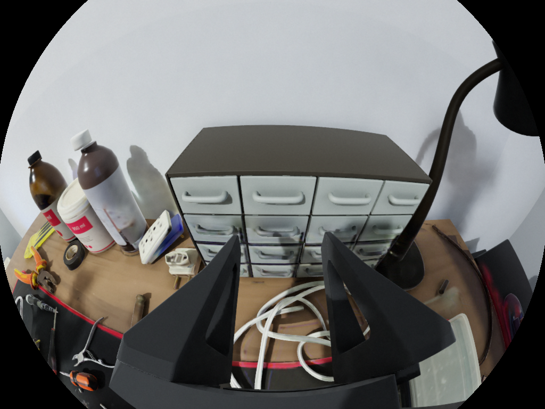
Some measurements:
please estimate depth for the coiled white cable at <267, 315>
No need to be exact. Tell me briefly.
The camera is separated from the coiled white cable at <267, 315> by 7in.
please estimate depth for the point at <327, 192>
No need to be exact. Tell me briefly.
The camera is separated from the point at <327, 192> by 5in.
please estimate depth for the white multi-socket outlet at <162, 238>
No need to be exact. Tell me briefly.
The camera is separated from the white multi-socket outlet at <162, 238> by 9in.
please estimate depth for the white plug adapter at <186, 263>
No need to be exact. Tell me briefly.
The camera is separated from the white plug adapter at <186, 263> by 8in.
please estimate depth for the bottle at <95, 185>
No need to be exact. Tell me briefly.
The camera is separated from the bottle at <95, 185> by 6in.
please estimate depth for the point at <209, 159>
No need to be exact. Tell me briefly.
The camera is separated from the point at <209, 159> by 5in.
